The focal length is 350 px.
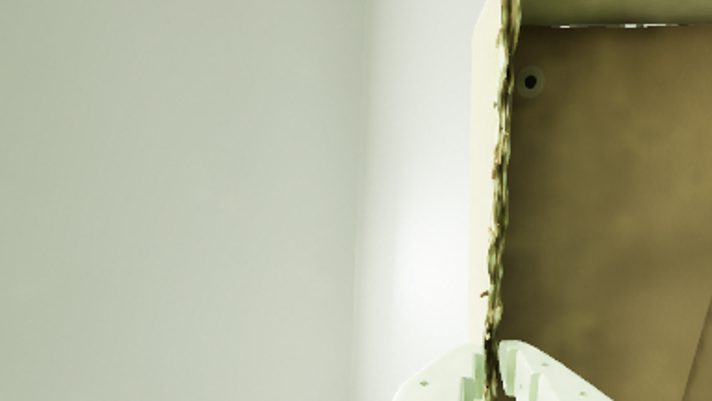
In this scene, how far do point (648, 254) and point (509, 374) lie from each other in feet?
0.215

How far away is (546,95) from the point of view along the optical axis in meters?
0.085

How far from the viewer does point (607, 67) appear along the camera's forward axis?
81 millimetres

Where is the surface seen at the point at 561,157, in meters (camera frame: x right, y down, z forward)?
(0.059, -0.011, 0.088)

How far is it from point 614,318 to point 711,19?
0.287 feet

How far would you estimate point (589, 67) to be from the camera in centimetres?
8.2

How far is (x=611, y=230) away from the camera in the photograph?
0.090 metres

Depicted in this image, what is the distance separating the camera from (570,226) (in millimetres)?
92

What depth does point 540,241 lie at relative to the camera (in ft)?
0.309

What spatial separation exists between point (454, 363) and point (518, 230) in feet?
0.156

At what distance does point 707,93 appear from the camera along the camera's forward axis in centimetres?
7.8

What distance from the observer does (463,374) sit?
60 mm

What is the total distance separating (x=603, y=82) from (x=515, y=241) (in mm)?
48

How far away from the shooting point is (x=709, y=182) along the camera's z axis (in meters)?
0.083

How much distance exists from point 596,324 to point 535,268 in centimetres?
3.2

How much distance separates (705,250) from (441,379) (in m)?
0.101

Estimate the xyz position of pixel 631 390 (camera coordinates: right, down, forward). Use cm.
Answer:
(10.3, 7.0, 10.3)

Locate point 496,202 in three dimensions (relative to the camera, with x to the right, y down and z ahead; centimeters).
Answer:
(3.0, 0.1, 6.5)
